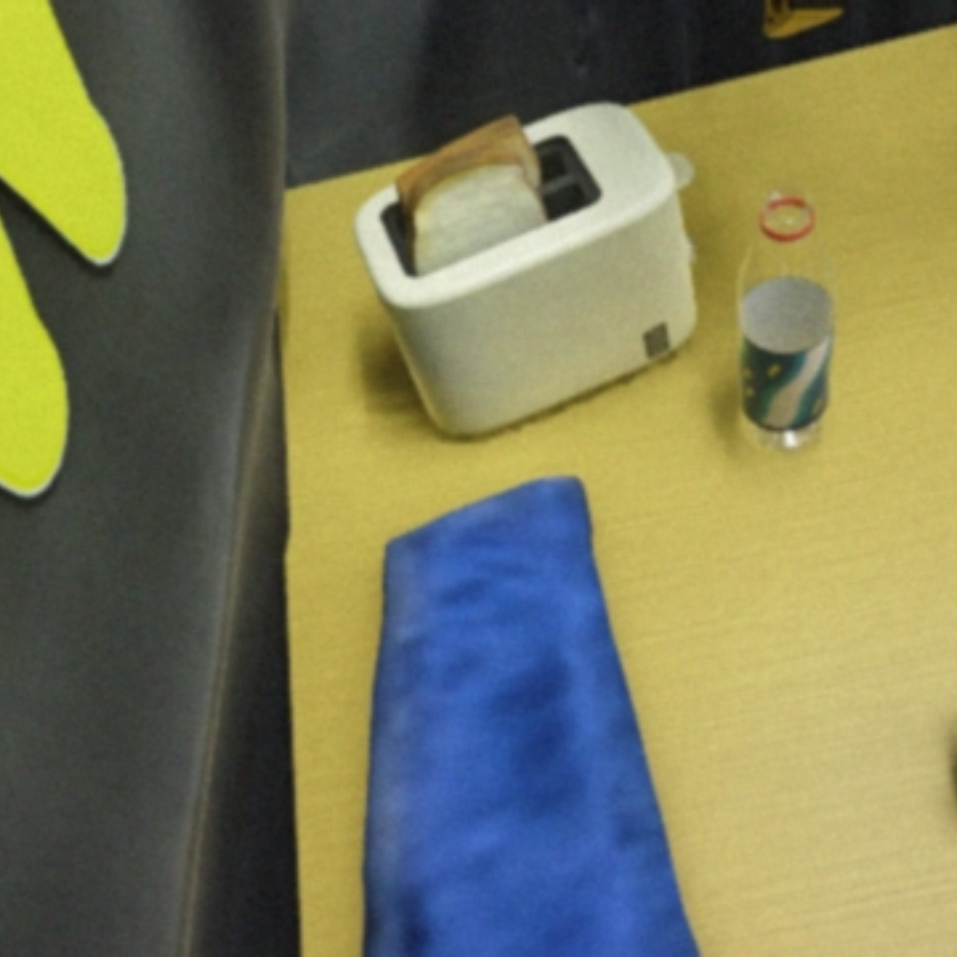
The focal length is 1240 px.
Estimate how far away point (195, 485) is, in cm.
67.7
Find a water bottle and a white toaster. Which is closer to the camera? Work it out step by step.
Water bottle: at (788, 245), depth: about 74.1 cm
White toaster: at (610, 296), depth: about 87.7 cm
Depths: 74.1 < 87.7
Closer: water bottle
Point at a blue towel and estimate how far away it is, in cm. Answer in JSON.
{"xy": [532, 705], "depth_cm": 79.5}
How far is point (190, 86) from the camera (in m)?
0.75
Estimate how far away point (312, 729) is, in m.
0.85
